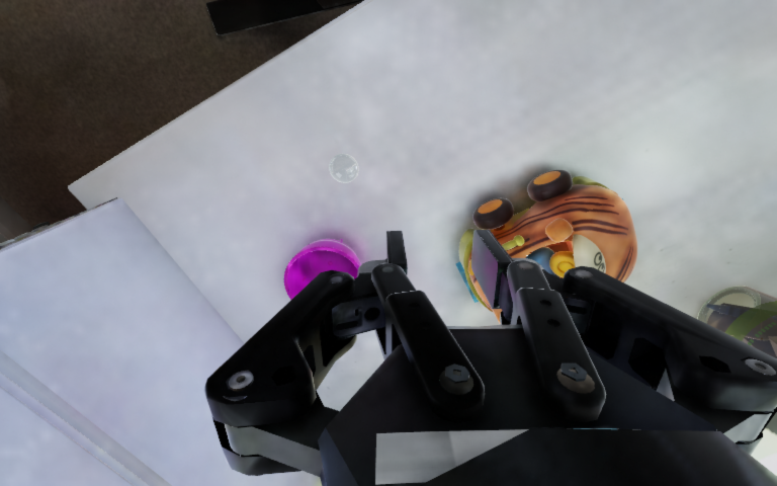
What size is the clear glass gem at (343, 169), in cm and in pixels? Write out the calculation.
Actual span ≈ 2.1 cm
Endpoints: (343, 153), (343, 183)
Apparent span = 183 - 153 = 30 px
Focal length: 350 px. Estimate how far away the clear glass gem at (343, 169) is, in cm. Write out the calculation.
Depth = focal length · actual span / apparent span = 350 · 2.1 / 30 = 24.5 cm
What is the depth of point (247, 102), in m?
0.24
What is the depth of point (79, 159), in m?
1.09
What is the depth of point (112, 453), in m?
0.18
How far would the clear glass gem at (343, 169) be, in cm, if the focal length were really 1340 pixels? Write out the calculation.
Depth = focal length · actual span / apparent span = 1340 · 2.1 / 30 = 93.8 cm
